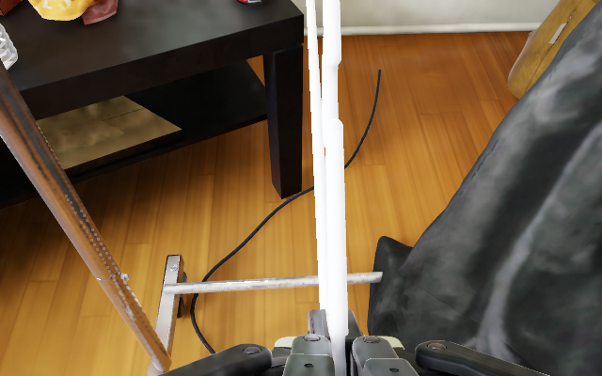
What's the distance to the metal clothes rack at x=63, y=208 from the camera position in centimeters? 37.4 centimetres
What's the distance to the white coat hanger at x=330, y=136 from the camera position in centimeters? 16.7 centimetres
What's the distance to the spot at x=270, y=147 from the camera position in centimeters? 92.9 centimetres
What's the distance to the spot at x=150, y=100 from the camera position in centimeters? 91.5 centimetres
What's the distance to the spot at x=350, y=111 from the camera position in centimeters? 119.9 centimetres
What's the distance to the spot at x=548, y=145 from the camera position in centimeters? 45.3 centimetres
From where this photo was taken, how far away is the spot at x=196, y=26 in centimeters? 66.2 centimetres
